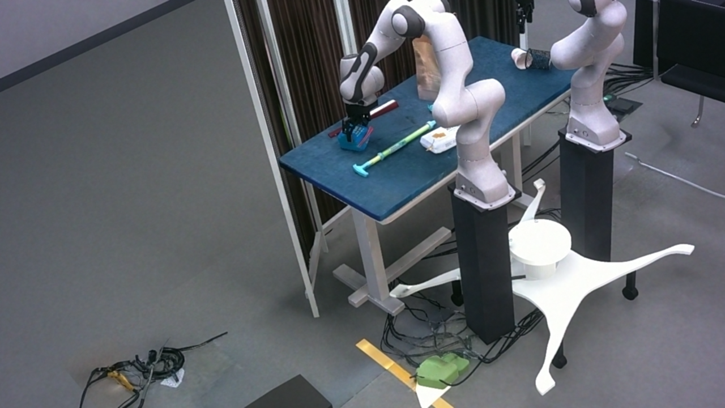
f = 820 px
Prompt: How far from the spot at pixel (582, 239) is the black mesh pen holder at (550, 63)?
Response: roughly 0.75 metres

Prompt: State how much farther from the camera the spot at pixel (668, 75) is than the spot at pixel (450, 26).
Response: roughly 1.11 metres

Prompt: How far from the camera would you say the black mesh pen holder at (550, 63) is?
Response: roughly 3.41 metres

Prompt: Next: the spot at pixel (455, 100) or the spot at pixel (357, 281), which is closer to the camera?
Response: the spot at pixel (455, 100)

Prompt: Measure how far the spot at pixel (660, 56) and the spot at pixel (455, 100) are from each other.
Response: roughly 1.45 metres

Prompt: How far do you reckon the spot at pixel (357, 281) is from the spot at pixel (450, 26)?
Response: roughly 1.41 metres

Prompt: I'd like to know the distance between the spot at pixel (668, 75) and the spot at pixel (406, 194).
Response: roughly 1.55 metres

